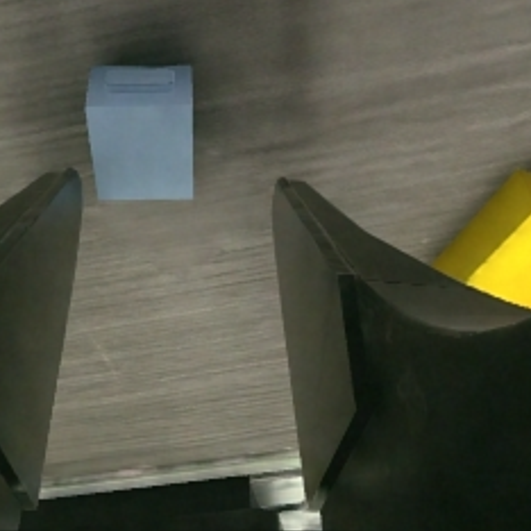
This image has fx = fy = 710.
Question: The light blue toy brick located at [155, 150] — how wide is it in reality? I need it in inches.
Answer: 0.8 in

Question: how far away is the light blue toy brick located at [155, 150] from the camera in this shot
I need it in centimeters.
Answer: 14.2 cm

